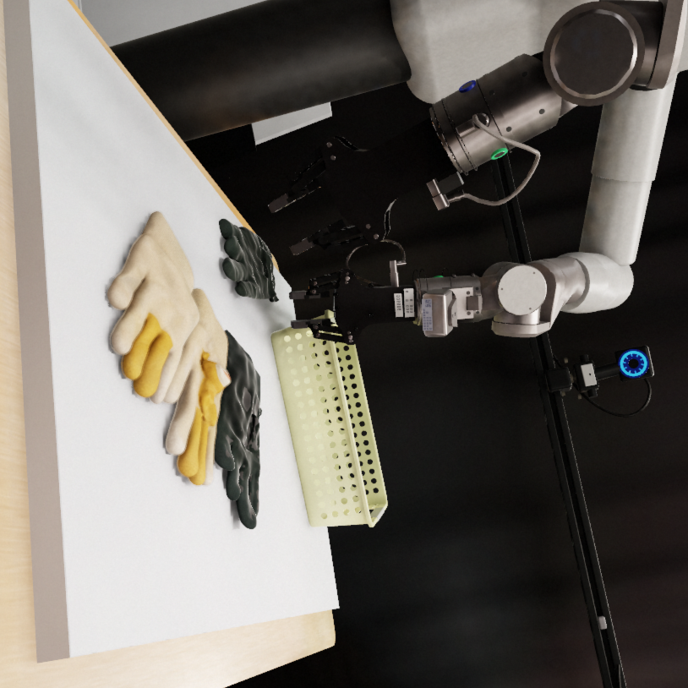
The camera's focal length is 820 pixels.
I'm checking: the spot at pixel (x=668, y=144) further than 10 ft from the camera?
No
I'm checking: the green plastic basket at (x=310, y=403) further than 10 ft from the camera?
No
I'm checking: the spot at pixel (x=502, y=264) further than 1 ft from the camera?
Yes
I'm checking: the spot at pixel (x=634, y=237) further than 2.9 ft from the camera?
Yes
